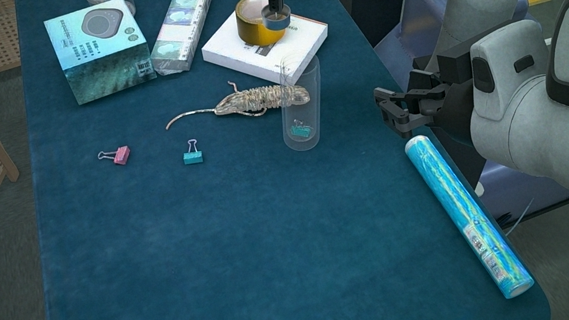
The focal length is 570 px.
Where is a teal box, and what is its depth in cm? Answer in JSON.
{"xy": [100, 37], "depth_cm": 109.7}
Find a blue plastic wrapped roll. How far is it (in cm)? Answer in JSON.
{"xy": [466, 220], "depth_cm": 87.1}
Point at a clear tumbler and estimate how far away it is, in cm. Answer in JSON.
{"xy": [305, 123], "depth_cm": 96.3}
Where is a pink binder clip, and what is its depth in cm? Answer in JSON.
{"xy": [122, 159], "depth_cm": 100.9}
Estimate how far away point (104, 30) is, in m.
1.110
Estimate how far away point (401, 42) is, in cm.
141.7
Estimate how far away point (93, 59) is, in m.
1.057
